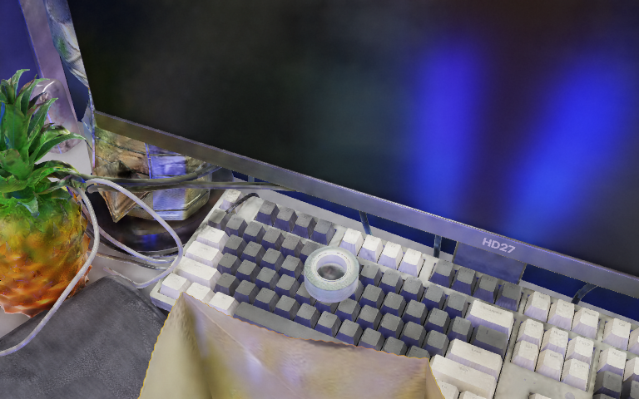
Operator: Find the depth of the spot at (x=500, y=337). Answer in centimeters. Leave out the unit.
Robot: 47.0
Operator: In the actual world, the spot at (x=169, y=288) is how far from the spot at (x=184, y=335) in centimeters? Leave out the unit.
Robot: 30.2
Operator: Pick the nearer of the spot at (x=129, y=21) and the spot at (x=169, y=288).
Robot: spot at (x=129, y=21)
